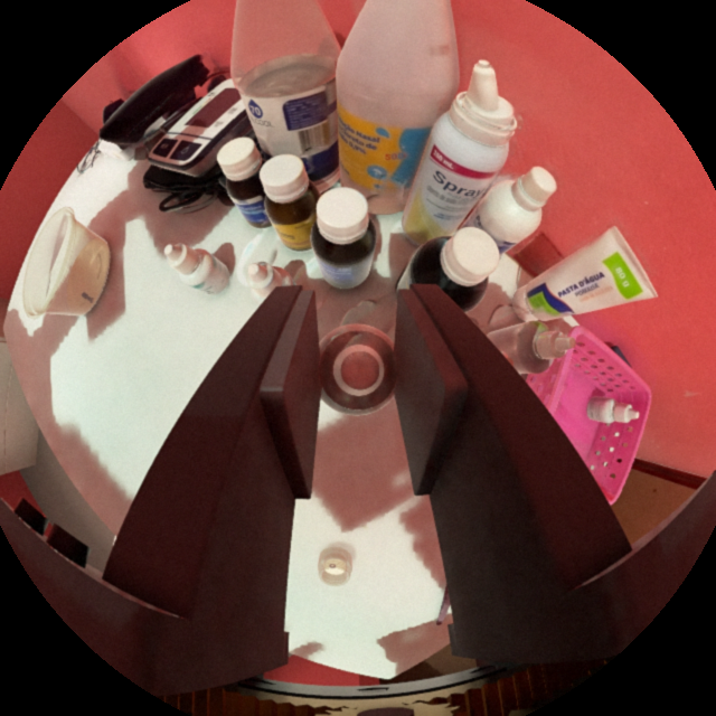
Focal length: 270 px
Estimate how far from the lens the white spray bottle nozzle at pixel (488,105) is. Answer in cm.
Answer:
7.5 centimetres
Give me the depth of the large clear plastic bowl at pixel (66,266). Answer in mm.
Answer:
137 millimetres
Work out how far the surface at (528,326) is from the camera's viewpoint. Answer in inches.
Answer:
6.0 inches
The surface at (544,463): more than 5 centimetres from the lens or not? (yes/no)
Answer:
no
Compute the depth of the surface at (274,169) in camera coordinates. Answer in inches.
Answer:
5.0 inches
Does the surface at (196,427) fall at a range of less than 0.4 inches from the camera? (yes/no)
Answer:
no
